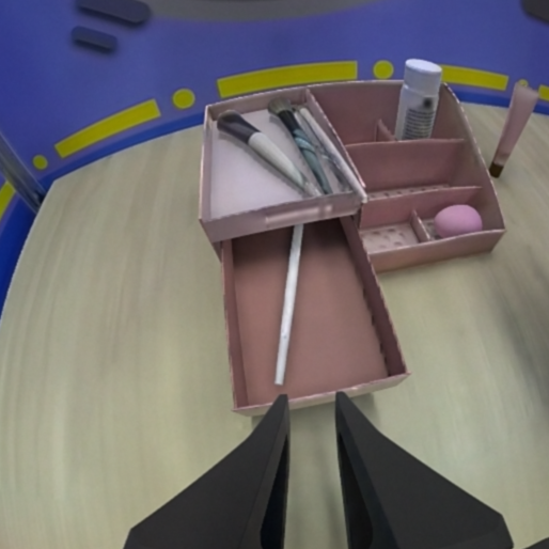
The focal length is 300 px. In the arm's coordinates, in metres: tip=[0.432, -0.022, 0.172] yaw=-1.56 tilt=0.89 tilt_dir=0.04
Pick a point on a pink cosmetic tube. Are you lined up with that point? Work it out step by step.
Pink cosmetic tube: pixel (514, 128)
Spot straight below the gripper: (316, 422)
Gap right in the image ≈ 0.262 m
Gap up in the image ≈ 0.273 m
Image right, in the arm's axes = (cos(yaw), sin(yaw)) = (cos(-1.56), sin(-1.56)) = (0.011, -1.000)
Image up, in the arm's axes = (-sin(yaw), cos(yaw)) = (1.000, 0.011)
Move = gap right × image right + gap up × image up = 0.262 × (0.011, -1.000) + 0.273 × (1.000, 0.011) = (0.276, -0.259) m
Target = tip + move = (0.432, -0.022) + (0.276, -0.259) = (0.708, -0.281) m
Distance to move = √(0.276² + (-0.259)²) = 0.378 m
Lined up (within 0.02 m)? 0.378 ≥ 0.02, so no
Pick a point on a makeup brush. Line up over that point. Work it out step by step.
Makeup brush: pixel (229, 123)
Spot straight below the gripper: (316, 422)
Gap right in the image ≈ -0.058 m
Gap up in the image ≈ 0.221 m
Image right, in the arm's axes = (cos(yaw), sin(yaw)) = (cos(-1.56), sin(-1.56)) = (0.011, -1.000)
Image up, in the arm's axes = (-sin(yaw), cos(yaw)) = (1.000, 0.011)
Move = gap right × image right + gap up × image up = -0.058 × (0.011, -1.000) + 0.221 × (1.000, 0.011) = (0.220, 0.060) m
Target = tip + move = (0.432, -0.022) + (0.220, 0.060) = (0.652, 0.038) m
Distance to move = √(0.220² + 0.060²) = 0.228 m
Lined up before moving (within 0.02 m)? 0.228 ≥ 0.02, so no
